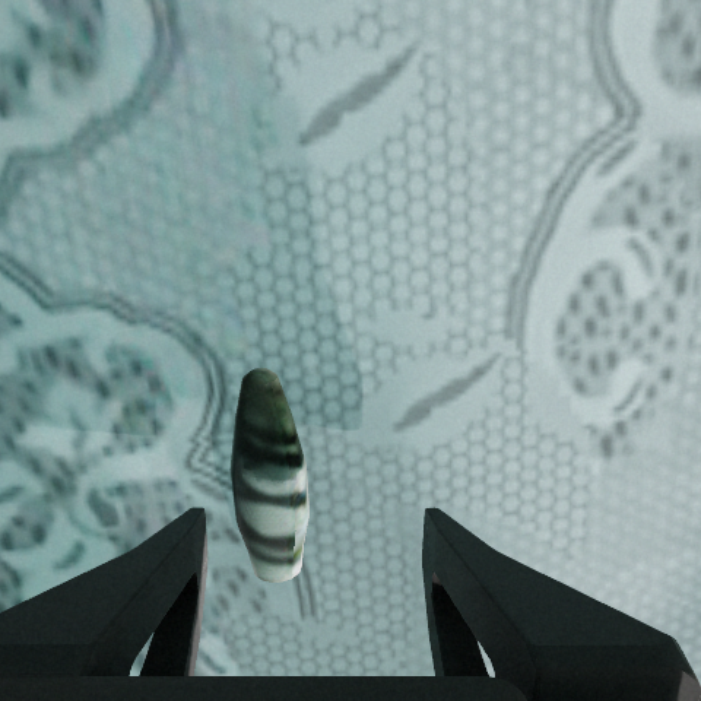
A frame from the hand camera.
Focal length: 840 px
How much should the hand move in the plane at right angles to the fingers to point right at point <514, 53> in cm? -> 4 cm right, 9 cm up.
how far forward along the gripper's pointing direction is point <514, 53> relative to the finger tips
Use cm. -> Approx. 3 cm.
